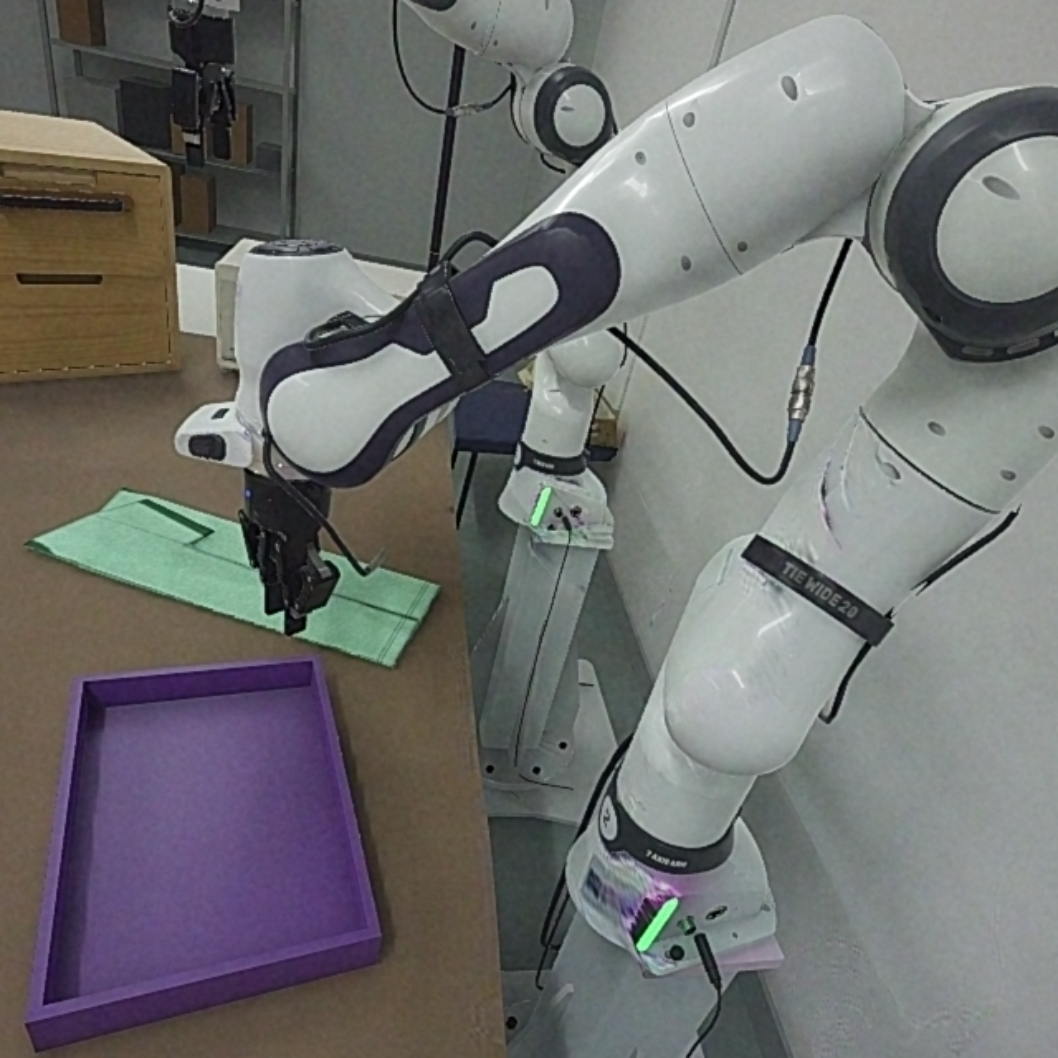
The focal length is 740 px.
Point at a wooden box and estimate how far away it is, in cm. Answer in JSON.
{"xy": [0, 240], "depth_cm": 104.9}
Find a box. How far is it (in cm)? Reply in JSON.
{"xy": [166, 915], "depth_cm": 53.9}
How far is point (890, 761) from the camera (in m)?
1.074
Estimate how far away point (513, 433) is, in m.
2.362
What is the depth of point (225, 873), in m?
0.574
